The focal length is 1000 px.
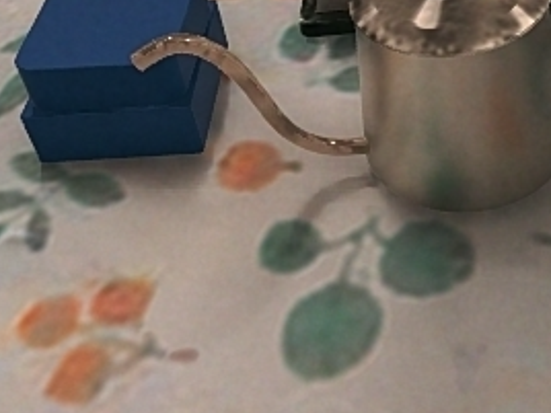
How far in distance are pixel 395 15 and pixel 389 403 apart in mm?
117

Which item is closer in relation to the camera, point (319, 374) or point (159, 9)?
point (319, 374)

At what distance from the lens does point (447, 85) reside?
30.7cm

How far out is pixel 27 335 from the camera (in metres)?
0.346

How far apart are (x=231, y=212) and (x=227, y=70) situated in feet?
0.208

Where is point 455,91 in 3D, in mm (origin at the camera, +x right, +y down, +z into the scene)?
(56, -36, 308)

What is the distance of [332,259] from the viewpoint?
344 mm

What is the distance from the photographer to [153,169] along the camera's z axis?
0.390 meters

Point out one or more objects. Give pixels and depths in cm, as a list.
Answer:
- silver metal pitcher (463, 134): 32.0 cm

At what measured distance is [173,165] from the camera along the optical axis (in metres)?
0.390

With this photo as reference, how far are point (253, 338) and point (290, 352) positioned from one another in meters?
0.014

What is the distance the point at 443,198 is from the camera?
0.342 metres

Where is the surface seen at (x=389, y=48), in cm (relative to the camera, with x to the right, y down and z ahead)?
(3.5, -4.8, 30.4)

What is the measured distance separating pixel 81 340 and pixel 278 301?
0.217ft

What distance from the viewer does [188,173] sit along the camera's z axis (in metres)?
0.385

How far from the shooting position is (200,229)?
36.4cm

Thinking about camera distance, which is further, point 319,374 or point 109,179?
point 109,179
